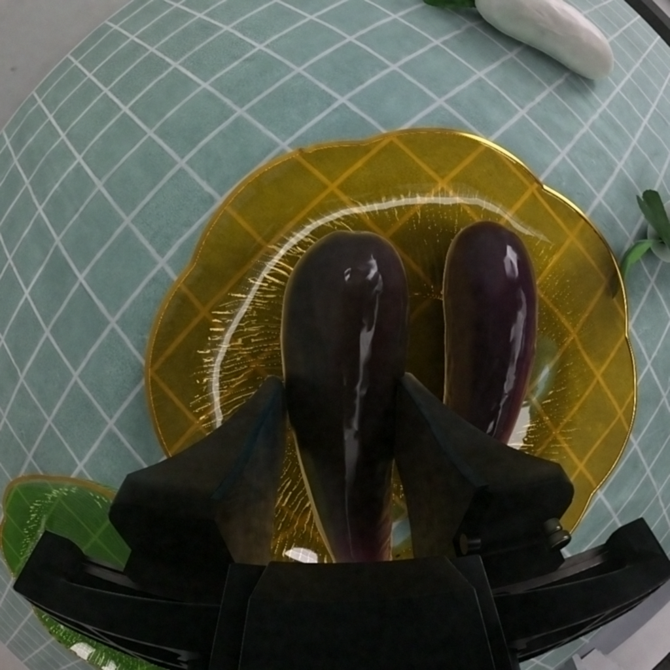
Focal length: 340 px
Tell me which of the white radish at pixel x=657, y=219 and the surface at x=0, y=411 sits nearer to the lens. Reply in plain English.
The white radish at pixel x=657, y=219 is closest.
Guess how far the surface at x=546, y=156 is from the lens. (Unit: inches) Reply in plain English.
It's about 6.7 inches away.
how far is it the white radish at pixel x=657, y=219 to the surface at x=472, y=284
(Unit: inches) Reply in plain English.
5.3 inches or so.
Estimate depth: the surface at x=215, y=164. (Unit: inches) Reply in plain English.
Estimated at 6.6 inches.
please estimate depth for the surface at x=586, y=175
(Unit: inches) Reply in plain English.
6.7 inches, roughly.
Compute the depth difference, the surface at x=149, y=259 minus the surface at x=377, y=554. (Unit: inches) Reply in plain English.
Around 2.5 inches deeper.
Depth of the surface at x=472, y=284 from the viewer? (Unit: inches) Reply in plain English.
Its depth is about 5.1 inches.
